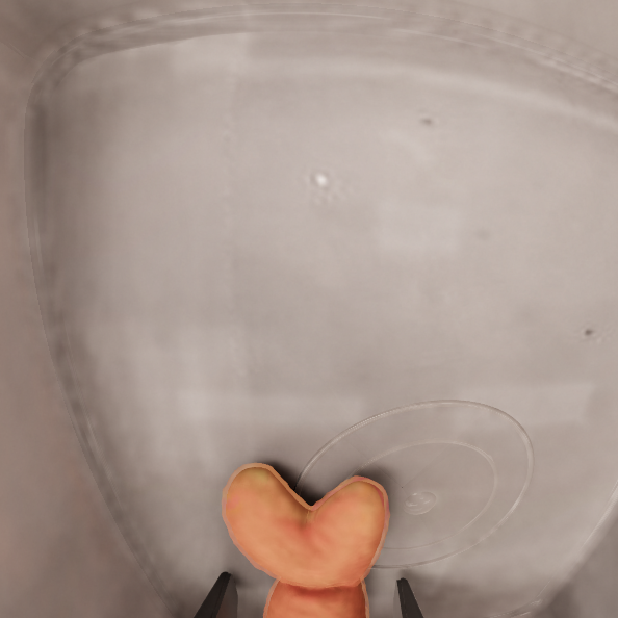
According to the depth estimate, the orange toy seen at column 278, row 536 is 2.3 in from the camera.
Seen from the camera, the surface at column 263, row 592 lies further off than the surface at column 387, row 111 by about 1.6 in.
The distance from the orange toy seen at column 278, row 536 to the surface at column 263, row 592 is 2.1 in.
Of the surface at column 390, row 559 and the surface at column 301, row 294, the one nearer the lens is the surface at column 301, row 294.
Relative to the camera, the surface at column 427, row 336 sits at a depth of 2.4 in.
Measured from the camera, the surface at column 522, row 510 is 3.0 in away.
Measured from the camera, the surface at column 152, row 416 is 2.7 in away.
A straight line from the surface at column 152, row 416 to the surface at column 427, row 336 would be 2.1 in long.
